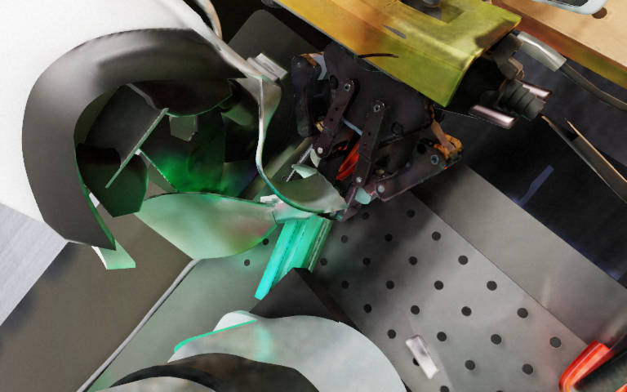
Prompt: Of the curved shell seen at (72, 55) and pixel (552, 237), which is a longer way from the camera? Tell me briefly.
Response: That's pixel (552, 237).

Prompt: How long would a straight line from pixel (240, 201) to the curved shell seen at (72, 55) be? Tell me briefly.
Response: Estimated: 139 millimeters.

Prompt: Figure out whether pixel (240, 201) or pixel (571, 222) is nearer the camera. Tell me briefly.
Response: The closer one is pixel (240, 201).

